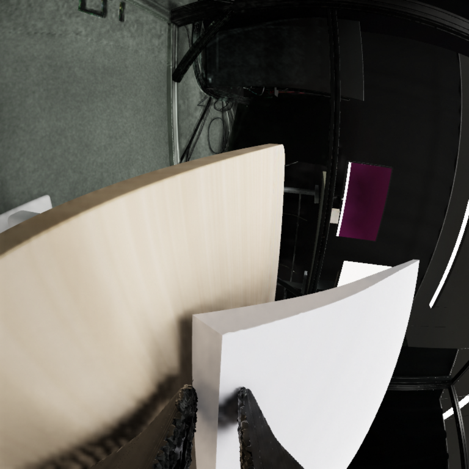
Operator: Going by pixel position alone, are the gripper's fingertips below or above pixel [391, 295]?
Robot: In the photo, the gripper's fingertips are below pixel [391, 295].
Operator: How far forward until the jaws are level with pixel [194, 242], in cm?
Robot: 2.7 cm in the pointing direction.
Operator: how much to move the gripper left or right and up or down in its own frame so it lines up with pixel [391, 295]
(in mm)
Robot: To center pixel [391, 295] on the tool axis, the gripper moves 179 mm to the right and 31 mm down.
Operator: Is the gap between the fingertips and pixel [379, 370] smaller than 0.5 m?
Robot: Yep.
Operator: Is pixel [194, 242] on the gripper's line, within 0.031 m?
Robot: Nope.
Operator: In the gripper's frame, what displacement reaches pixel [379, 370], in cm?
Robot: Shift 22.0 cm to the right, 17.0 cm down and 13.3 cm forward.
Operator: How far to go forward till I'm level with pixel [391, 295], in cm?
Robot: Still 12.3 cm.
